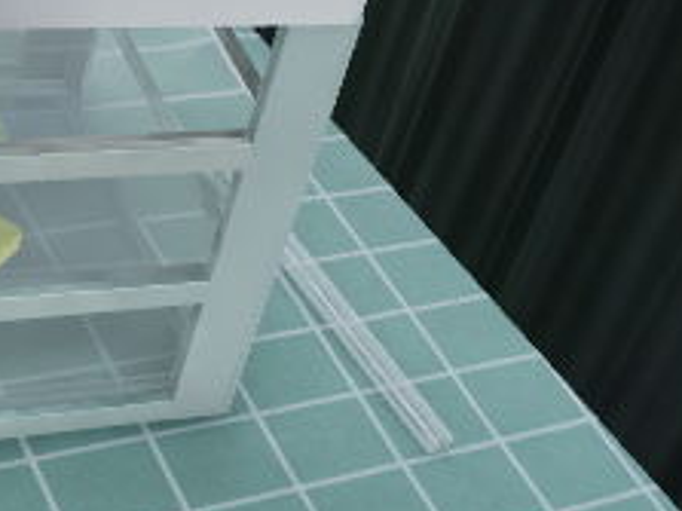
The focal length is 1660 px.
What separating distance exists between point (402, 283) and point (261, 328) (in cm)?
7.6

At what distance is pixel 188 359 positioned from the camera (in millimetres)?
592

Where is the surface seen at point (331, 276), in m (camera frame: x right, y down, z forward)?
(-0.004, 0.009, 0.702)

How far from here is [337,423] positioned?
25.08 inches

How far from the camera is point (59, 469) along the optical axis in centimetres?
58.0

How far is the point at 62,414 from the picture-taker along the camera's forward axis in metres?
0.586

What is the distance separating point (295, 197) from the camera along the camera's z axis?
1.824 feet

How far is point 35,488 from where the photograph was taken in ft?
1.875

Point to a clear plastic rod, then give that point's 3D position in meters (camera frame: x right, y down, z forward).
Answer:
[331, 304], at (-0.004, 0.020, 0.677)

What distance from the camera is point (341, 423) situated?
0.638 meters

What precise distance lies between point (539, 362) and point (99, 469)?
205mm

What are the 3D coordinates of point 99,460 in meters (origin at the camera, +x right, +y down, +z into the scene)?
(-0.086, 0.073, 0.589)

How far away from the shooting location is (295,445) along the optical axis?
2.042 feet
